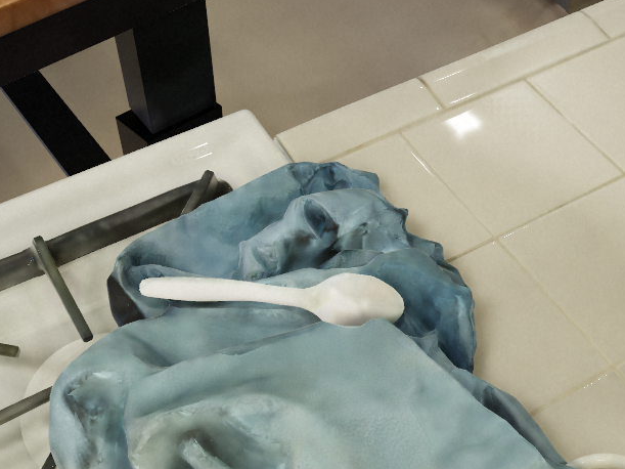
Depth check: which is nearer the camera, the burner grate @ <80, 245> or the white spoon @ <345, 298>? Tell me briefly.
Looks like the white spoon.
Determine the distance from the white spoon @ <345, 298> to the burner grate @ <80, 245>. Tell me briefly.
197 millimeters or so.
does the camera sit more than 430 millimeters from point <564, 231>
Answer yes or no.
yes
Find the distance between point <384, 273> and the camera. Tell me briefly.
Roughly 513 millimeters.
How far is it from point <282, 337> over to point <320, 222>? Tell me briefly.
~109 millimeters
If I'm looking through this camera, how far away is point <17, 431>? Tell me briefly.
552 millimeters.
